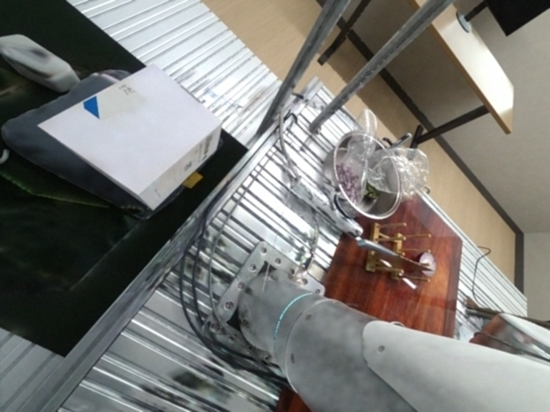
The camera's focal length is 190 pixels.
- estimated 3D distance, pixel (324, 294) to the clear plastic bag located at (358, 149): 41 cm
- estimated 3D distance, the whitish block located at (41, 64) to the knife located at (398, 262): 102 cm
- estimated 3D distance, the wooden rack located at (397, 243) to the white cardboard box located at (153, 118): 76 cm
- estimated 3D distance, pixel (135, 104) to pixel (64, 225): 31 cm
- estimated 3D distance, pixel (16, 319) to pixel (141, 35): 75 cm
- estimated 3D distance, pixel (49, 94) to pixel (487, 260): 168 cm
- sensor-to-pixel (64, 225) distance: 40 cm
